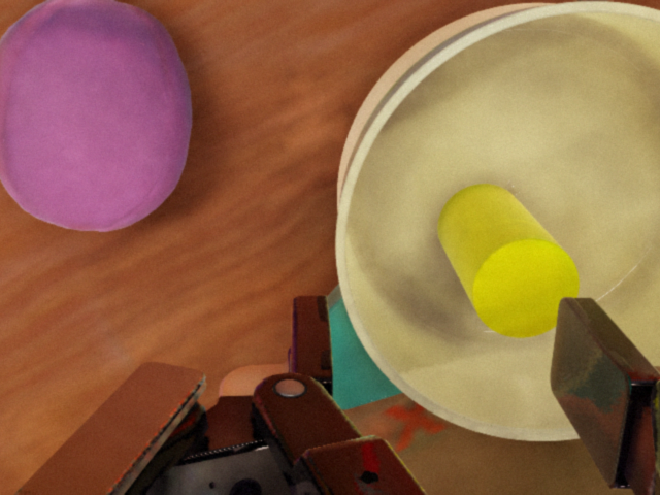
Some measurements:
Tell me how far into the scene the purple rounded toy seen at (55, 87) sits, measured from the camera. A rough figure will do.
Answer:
20 centimetres
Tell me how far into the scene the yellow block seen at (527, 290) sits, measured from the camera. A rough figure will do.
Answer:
22 centimetres
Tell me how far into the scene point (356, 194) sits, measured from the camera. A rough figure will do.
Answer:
27 centimetres
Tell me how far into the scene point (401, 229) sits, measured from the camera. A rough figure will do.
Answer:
27 centimetres
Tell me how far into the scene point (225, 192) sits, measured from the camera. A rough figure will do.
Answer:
27 centimetres
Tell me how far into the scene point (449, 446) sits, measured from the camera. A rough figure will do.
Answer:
29 centimetres
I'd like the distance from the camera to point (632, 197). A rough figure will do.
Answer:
27 centimetres
